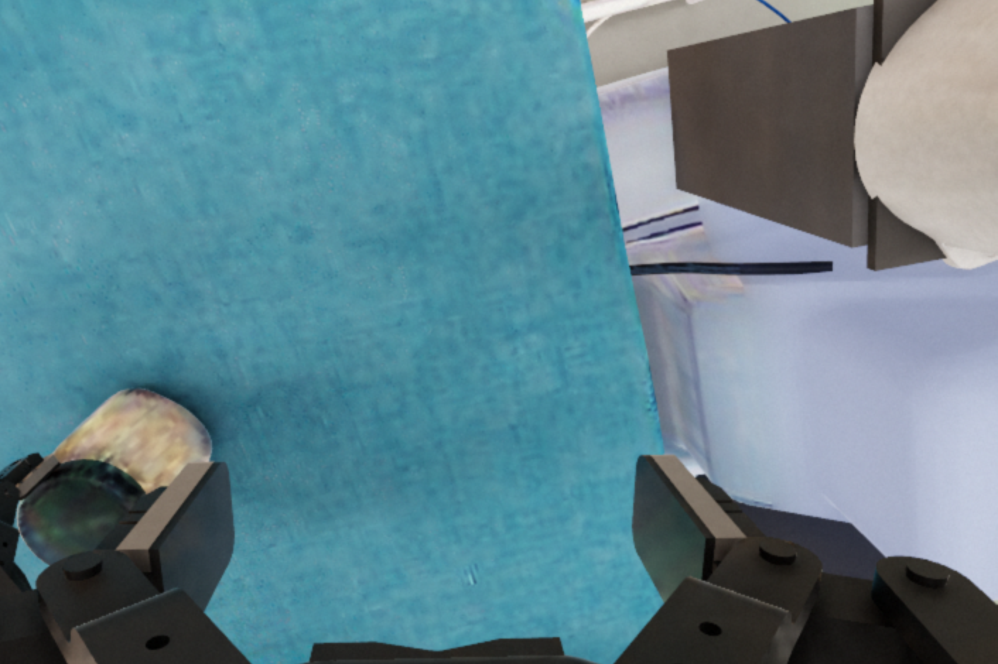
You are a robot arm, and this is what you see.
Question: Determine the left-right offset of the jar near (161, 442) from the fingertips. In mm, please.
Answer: 163 mm left

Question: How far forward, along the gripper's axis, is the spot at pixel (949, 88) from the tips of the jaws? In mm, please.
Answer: roughly 228 mm

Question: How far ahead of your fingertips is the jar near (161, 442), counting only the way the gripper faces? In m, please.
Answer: roughly 0.255 m

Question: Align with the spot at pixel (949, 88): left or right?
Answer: right

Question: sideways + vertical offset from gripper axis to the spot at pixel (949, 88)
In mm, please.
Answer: 265 mm right, 109 mm up

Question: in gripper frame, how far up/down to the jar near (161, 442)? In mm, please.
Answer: 90 mm down

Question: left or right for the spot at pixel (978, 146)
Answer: right

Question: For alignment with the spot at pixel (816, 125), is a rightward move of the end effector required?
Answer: yes

